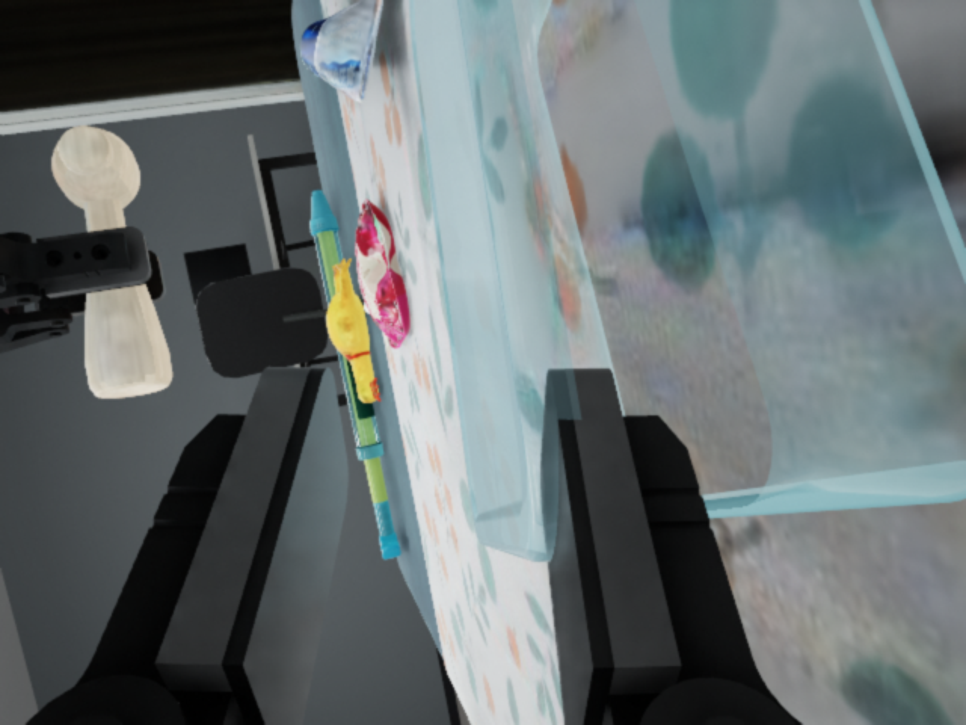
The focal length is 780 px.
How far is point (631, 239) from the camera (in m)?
0.184
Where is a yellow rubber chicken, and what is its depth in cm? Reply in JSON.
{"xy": [341, 333], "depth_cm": 79.8}
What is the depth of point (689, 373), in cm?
17.0
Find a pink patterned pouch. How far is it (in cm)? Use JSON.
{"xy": [382, 259], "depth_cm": 51.9}
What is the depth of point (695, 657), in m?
0.063
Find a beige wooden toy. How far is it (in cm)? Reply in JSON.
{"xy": [115, 348], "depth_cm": 29.8}
